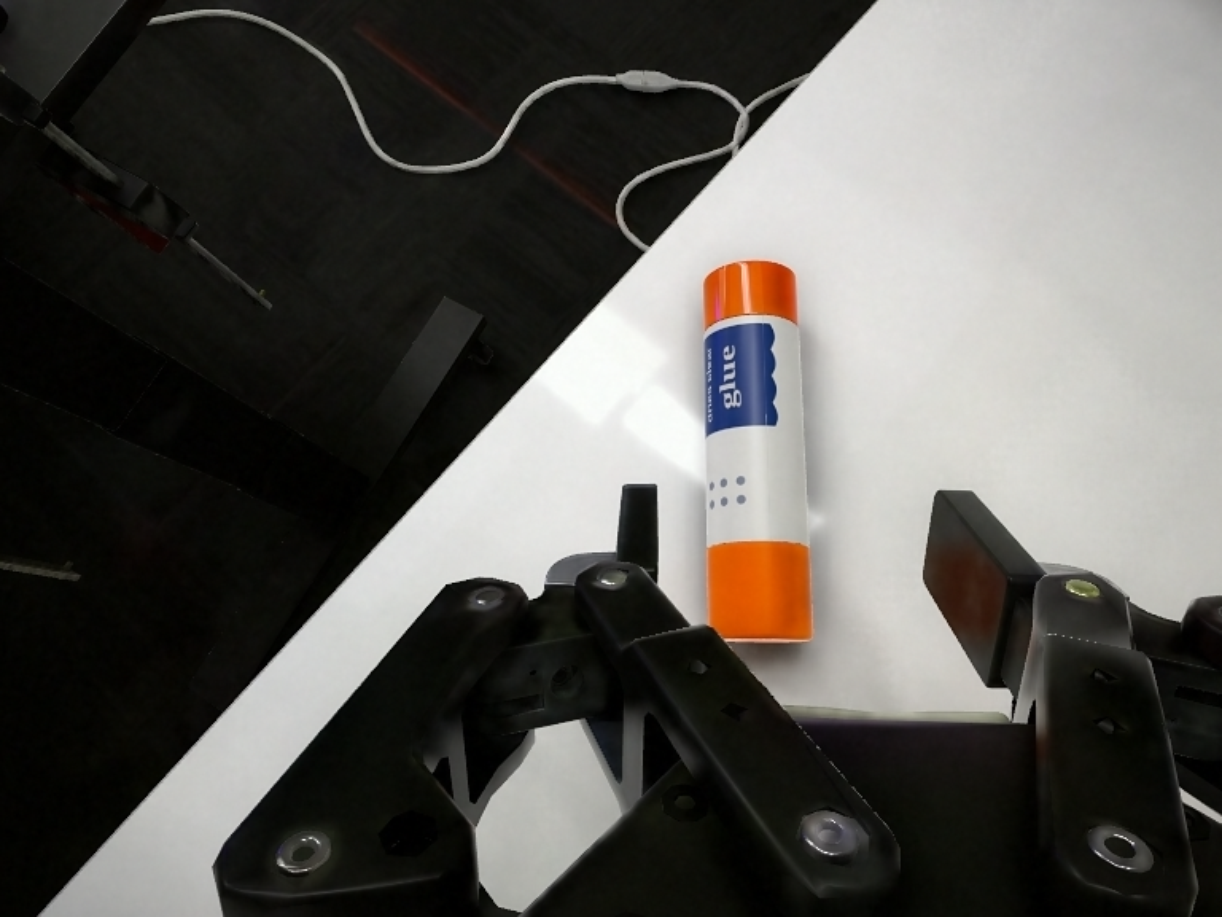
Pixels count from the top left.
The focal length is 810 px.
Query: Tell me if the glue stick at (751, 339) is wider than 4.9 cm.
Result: no
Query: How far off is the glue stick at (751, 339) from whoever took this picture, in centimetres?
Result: 21.9
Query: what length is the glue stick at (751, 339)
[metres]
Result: 0.078
